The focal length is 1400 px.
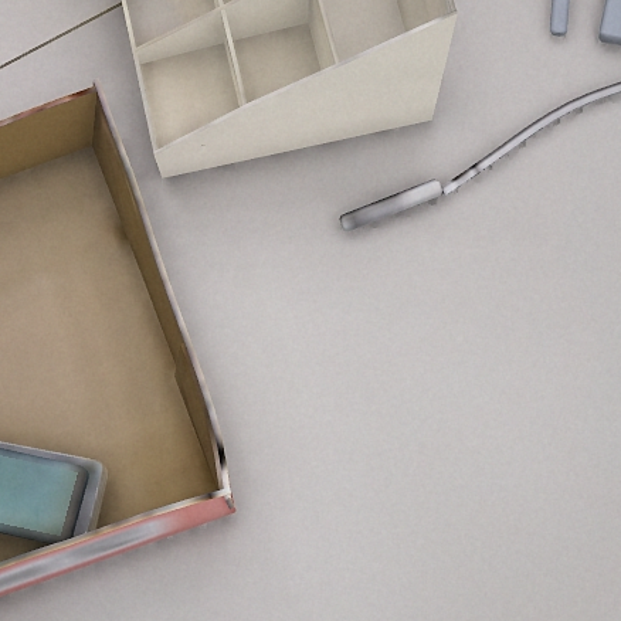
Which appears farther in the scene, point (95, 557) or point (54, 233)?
point (54, 233)

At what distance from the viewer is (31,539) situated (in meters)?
0.698

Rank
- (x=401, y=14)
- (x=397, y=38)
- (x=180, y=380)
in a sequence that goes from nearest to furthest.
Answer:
(x=397, y=38) → (x=180, y=380) → (x=401, y=14)

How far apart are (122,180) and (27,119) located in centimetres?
5.7

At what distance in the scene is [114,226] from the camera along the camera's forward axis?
0.773 meters

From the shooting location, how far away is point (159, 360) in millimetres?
749

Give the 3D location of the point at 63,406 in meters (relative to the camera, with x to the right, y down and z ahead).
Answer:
(-0.131, 0.051, 0.744)

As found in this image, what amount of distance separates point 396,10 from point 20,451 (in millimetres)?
327

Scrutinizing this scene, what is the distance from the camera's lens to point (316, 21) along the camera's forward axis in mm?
730

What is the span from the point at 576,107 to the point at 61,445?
1.108ft

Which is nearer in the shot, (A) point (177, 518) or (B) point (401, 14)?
(A) point (177, 518)

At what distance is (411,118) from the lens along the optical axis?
30.67 inches

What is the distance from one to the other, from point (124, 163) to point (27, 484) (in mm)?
168

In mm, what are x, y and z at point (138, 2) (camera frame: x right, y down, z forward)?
(-95, -170, 776)

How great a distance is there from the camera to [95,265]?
76.7 cm

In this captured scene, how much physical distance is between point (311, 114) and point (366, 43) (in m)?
0.082

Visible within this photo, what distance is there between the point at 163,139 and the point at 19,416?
0.165m

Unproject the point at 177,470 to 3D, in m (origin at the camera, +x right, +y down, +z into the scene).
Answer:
(-0.069, 0.083, 0.731)

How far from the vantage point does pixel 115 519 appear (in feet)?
2.379

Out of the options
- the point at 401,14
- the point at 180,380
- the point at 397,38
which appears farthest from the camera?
the point at 401,14

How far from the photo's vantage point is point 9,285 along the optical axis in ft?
2.512

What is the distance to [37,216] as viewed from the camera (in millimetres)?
777

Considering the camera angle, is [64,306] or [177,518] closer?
[177,518]
